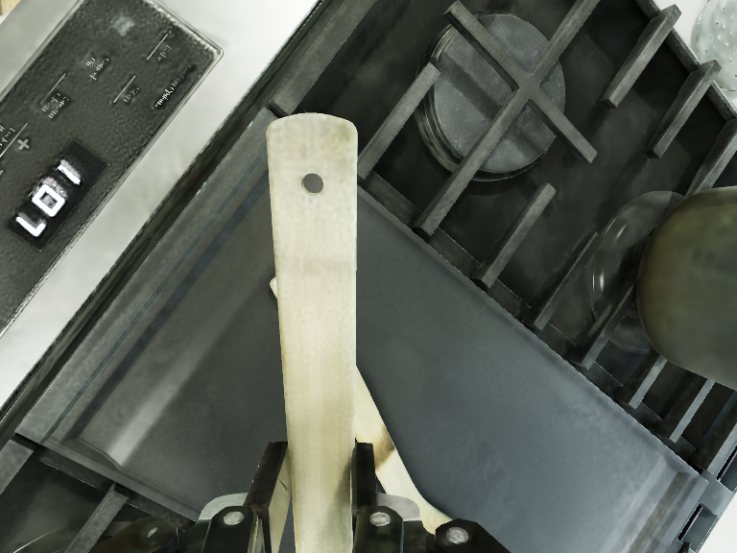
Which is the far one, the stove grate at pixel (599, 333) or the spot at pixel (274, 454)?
the stove grate at pixel (599, 333)
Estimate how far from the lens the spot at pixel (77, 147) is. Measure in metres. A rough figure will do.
about 0.30 metres
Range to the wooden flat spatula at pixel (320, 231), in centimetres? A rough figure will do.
about 15 centimetres
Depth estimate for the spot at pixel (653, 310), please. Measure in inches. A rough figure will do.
about 16 inches
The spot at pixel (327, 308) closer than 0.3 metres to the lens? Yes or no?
yes
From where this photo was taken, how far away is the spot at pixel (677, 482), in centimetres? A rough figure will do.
about 47 centimetres
